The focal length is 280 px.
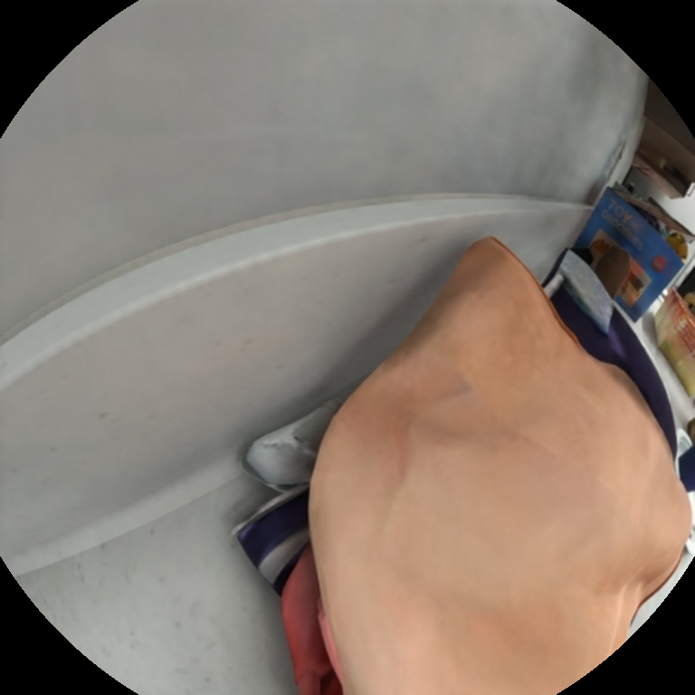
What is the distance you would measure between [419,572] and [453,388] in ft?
0.169

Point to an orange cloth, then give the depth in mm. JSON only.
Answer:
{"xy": [478, 438], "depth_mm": 72}

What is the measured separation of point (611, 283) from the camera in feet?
0.955

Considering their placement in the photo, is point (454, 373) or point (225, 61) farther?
point (454, 373)

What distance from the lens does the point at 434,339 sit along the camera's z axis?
2.85 inches

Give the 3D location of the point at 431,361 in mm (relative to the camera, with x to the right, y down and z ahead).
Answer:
(23, 4, 73)

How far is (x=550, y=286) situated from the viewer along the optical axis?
0.118m

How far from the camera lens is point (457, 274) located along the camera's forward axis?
8.4 centimetres

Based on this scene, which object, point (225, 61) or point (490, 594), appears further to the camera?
point (490, 594)

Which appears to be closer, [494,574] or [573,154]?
[494,574]

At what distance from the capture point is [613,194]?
26.8 cm

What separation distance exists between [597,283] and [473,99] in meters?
0.120

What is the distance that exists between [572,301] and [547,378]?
3.11 inches

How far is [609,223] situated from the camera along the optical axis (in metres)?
0.299

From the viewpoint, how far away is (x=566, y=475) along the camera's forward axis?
0.055 m

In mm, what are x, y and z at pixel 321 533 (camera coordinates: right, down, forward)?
(-7, 48, 61)

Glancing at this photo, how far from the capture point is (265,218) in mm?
60

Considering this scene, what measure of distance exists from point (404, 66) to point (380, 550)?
122 mm
